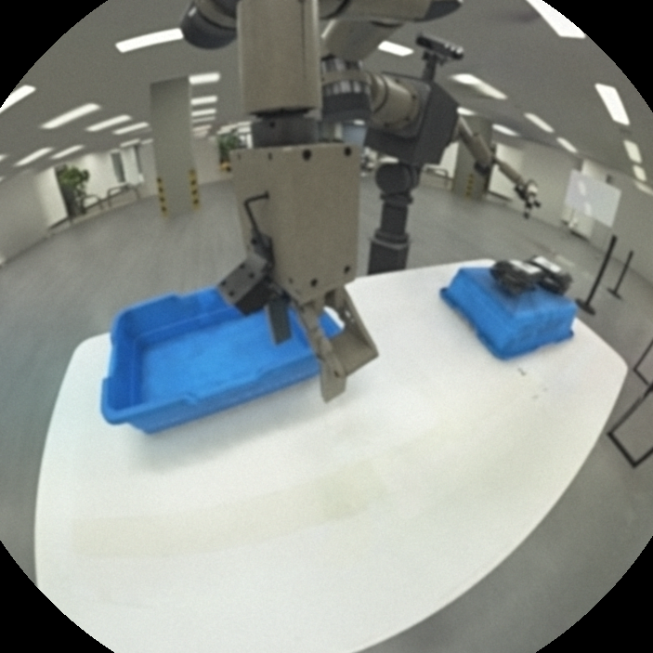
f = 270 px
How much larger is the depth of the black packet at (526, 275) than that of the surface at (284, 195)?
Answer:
about 275 millimetres
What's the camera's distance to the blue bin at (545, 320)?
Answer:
about 406 millimetres
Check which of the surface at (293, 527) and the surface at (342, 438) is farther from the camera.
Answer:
the surface at (342, 438)
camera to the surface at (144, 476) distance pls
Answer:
about 236 millimetres
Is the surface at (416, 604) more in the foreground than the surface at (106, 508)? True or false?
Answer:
true
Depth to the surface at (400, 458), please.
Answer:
about 283 millimetres
